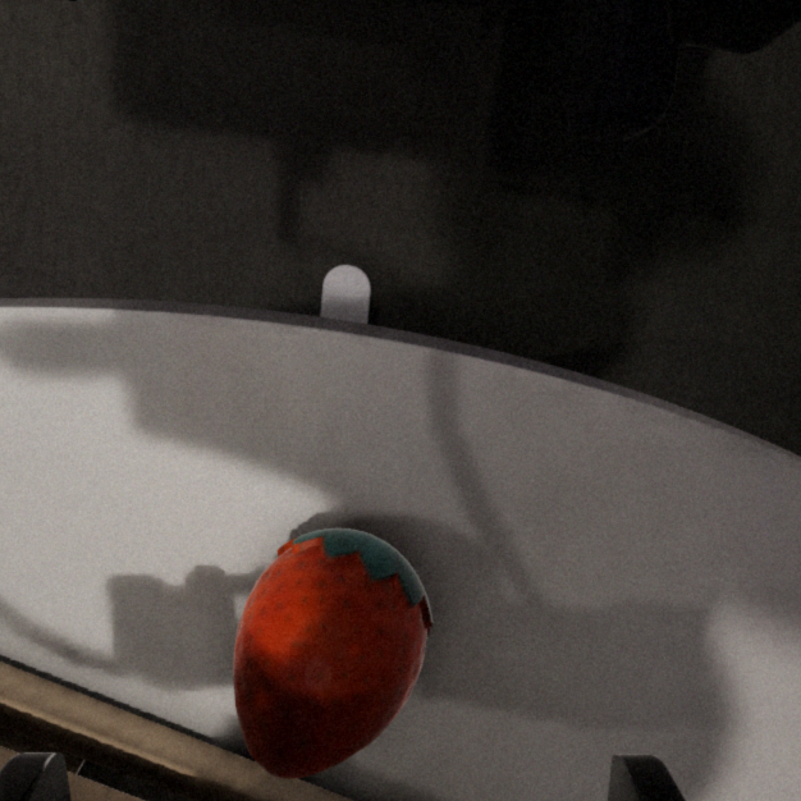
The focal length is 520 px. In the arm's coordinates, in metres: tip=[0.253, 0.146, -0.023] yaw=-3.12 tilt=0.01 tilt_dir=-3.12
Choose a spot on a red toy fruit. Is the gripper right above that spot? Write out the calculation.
Red toy fruit: at (357, 616)
Where the gripper would land: (344, 700)
Error right in the image ≈ 0.003 m
Error up in the image ≈ 0.013 m
Image right, in the arm's axes = (cos(yaw), sin(yaw)) = (cos(-3.12), sin(-3.12)) = (-1.000, -0.022)
Image up, in the arm's axes = (-sin(yaw), cos(yaw)) = (0.022, -1.000)
Move = error right * image right + error up * image up = 0.003 * (-1.000, -0.022) + 0.013 * (0.022, -1.000) = (-0.003, -0.013) m
New position = tip + move = (0.253, 0.146) + (-0.003, -0.013) = (0.250, 0.133) m
Length of the move = sqrt((-0.003)^2 + (-0.013)^2) = 0.013 m
Lined up (within 0.02 m)? 0.013 < 0.02, so yes
